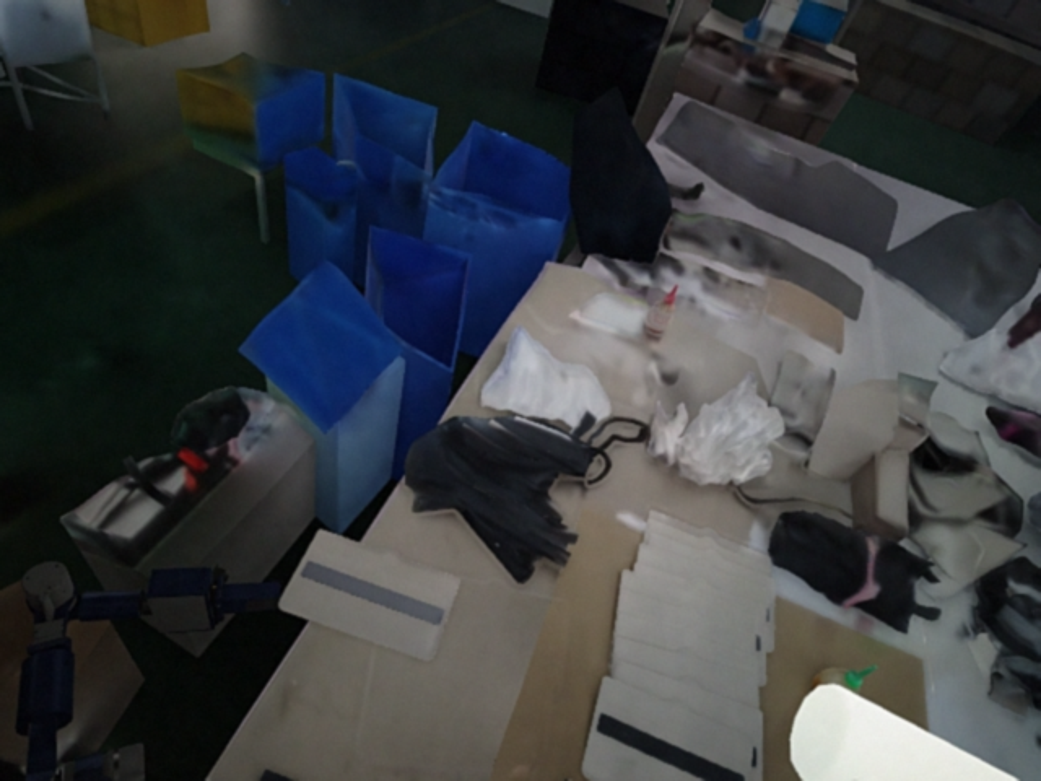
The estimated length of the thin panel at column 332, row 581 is 28 cm.
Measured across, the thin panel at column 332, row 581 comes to 16 cm.
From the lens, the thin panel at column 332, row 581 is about 110 cm away.
